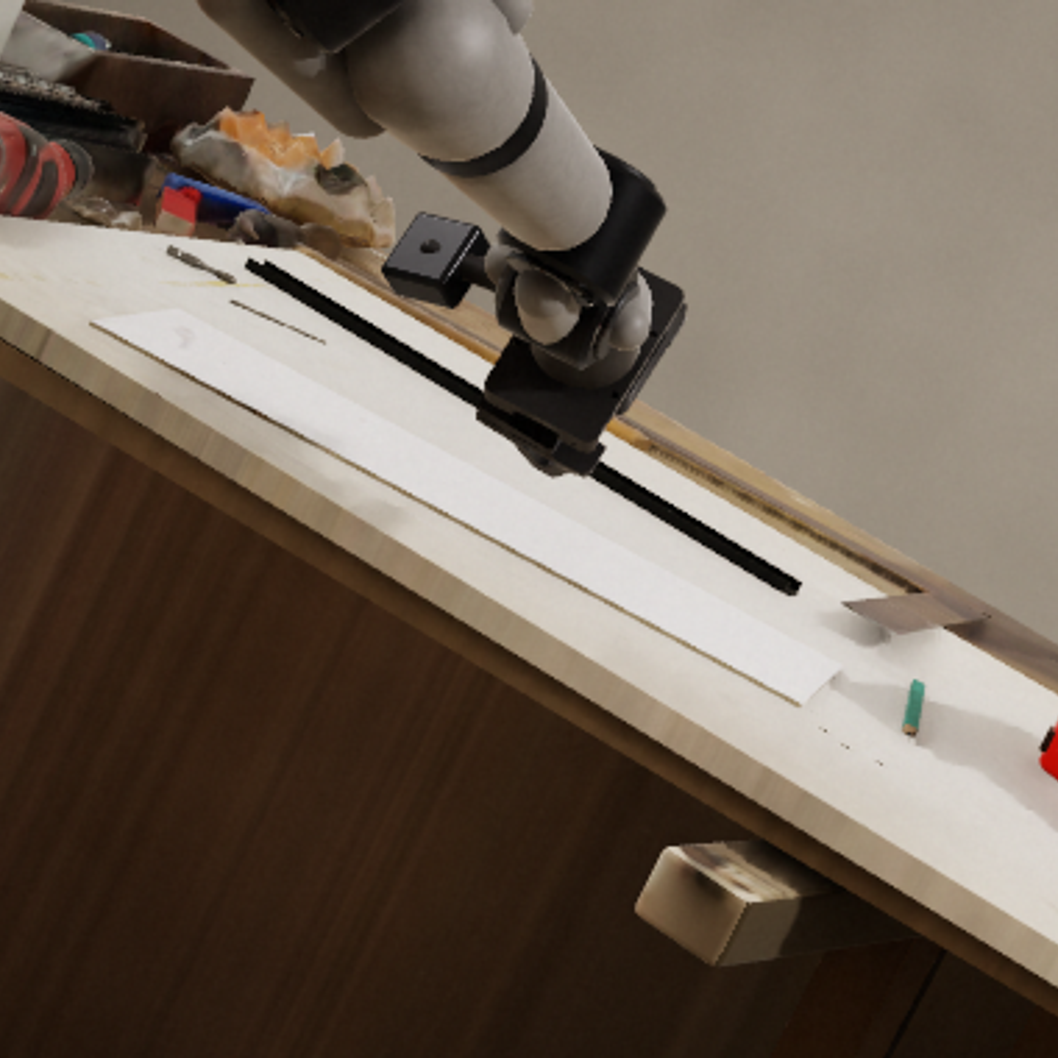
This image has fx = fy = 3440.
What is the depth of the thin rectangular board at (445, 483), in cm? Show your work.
Actual size ~ 45.4 cm
Endpoints: (130, 314), (822, 687)
Apparent size = sqrt((822 - 130)**2 + (687 - 314)**2) = 786 px
Distance from the camera = focal length * actual size / apparent size = 3440 * 45.4 / 786 = 198.7 cm
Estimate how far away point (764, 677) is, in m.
1.894
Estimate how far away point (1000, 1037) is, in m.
2.512
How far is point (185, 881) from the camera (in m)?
2.850
